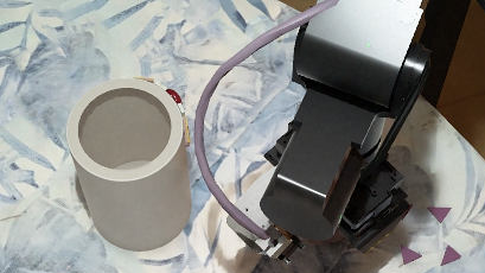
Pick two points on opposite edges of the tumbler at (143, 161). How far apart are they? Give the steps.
Physical size ≈ 9.1 cm
Opposite edges: (79, 178), (186, 151)
Apparent size = √((186 - 79)² + (178 - 151)²) = 110 px
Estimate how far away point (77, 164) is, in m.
0.866
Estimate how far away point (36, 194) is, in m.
1.014
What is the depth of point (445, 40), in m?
1.282
